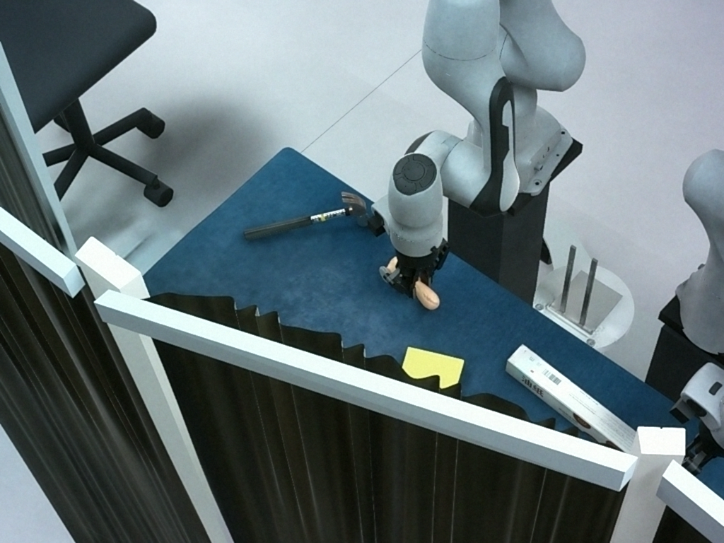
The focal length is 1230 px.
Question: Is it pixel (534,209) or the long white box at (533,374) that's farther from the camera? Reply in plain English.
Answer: In terms of distance to the camera, between pixel (534,209) and the long white box at (533,374) the larger belongs to pixel (534,209).

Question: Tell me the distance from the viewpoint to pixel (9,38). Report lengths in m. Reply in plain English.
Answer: Pixel (9,38) has a depth from the camera of 2.85m.

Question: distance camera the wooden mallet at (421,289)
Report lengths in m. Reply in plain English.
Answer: From the viewpoint of this photo, the wooden mallet at (421,289) is 2.17m away.

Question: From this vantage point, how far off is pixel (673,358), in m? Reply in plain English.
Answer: From the viewpoint of this photo, pixel (673,358) is 2.20m away.

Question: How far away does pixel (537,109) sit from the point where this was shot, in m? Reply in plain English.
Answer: Seen from the camera, pixel (537,109) lies at a depth of 2.31m.

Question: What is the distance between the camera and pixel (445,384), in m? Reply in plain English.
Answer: In camera coordinates, pixel (445,384) has a depth of 2.09m.

